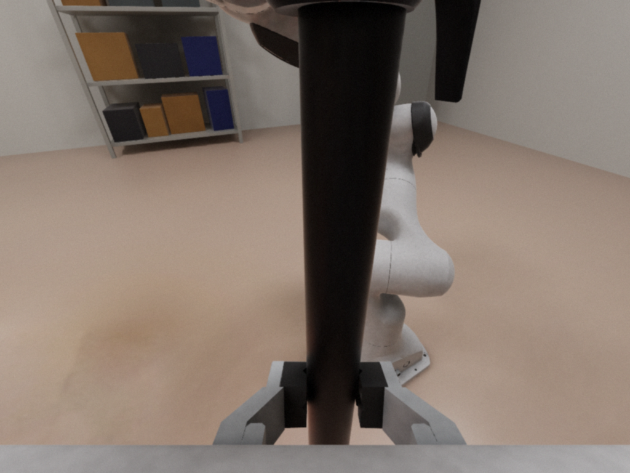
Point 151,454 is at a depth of 7.0 cm.
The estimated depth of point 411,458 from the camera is 6.9 cm.
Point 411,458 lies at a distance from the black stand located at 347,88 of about 8.2 cm.
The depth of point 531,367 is 77.6 cm.
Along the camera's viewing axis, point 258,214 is 150.3 cm out.
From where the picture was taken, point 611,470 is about 6.5 cm away.
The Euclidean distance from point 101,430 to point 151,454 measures 84.6 cm.
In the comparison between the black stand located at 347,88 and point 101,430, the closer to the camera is the black stand located at 347,88.
